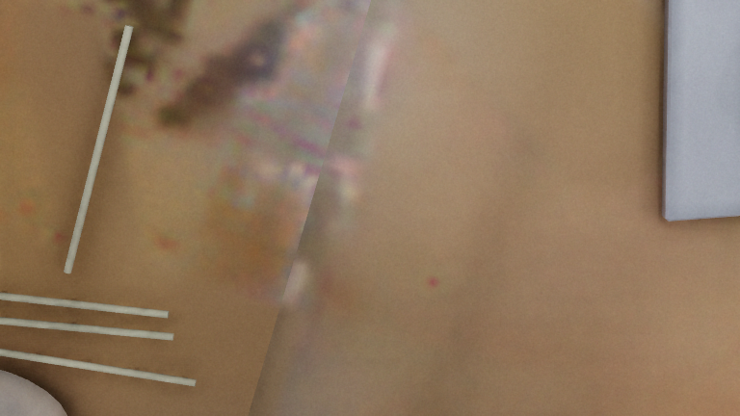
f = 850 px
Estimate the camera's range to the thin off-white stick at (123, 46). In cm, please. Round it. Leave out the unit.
19

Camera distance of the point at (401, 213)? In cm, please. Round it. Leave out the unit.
21

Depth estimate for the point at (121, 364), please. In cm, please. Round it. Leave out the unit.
22

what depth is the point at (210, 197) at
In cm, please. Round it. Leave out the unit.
20

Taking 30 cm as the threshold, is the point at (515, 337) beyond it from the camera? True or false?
False.

